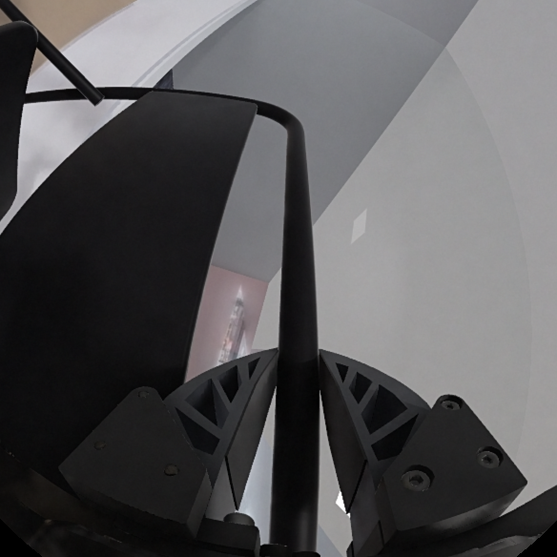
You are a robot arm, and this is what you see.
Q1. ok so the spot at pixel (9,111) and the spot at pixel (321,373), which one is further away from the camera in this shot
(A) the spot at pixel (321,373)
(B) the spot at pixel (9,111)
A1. B

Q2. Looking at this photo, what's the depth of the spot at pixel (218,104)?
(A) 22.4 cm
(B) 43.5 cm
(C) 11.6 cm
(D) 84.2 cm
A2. A

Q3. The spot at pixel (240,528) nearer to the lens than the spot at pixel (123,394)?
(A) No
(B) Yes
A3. B

